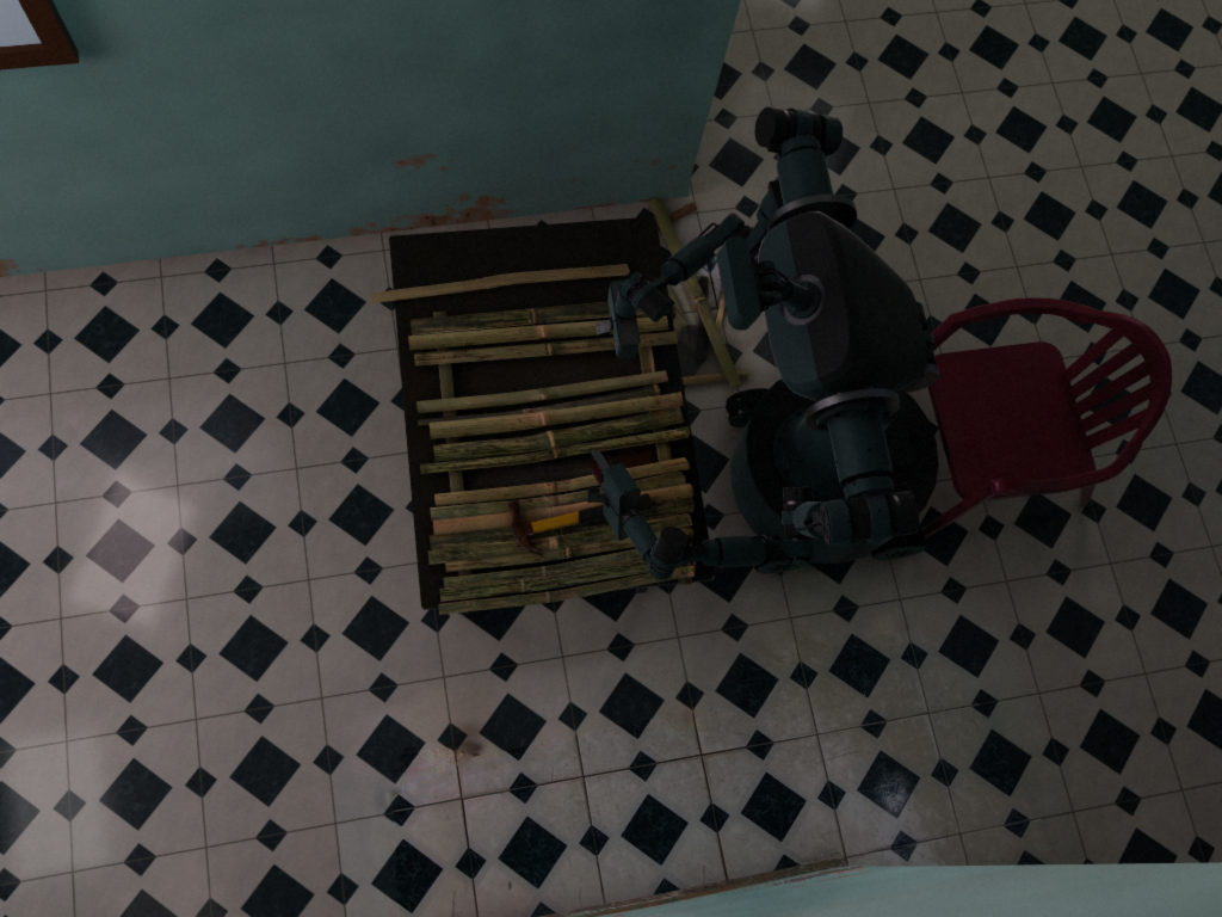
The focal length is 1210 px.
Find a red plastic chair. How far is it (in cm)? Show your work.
Location: (1029, 443)
Endpoints: (935, 415), (1154, 426)
Size in pixels = √((1154 − 935)² + (426 − 415)²) = 219 px
True size ≈ 51.3 cm
Depth = focal length × true size / size in pixels = 1210 × 51.3 / 219 = 283.4 cm
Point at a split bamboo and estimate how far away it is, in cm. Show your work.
Location: (454, 548)
Endpoints: (420, 464), (669, 442)
Size in pixels = √((669 − 420)² + (464 − 442)²) = 250 px
True size ≈ 55.6 cm
Depth = focal length × true size / size in pixels = 1210 × 55.6 / 250 = 269.1 cm
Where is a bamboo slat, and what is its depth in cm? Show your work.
Location: (394, 294)
Endpoints: (369, 295), (627, 267)
Size in pixels = √((627 − 369)² + (295 − 267)²) = 260 px
True size ≈ 60.4 cm
Depth = focal length × true size / size in pixels = 1210 × 60.4 / 260 = 281.1 cm
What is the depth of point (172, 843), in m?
2.85
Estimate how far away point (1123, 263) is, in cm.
358.4
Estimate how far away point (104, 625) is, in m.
2.99
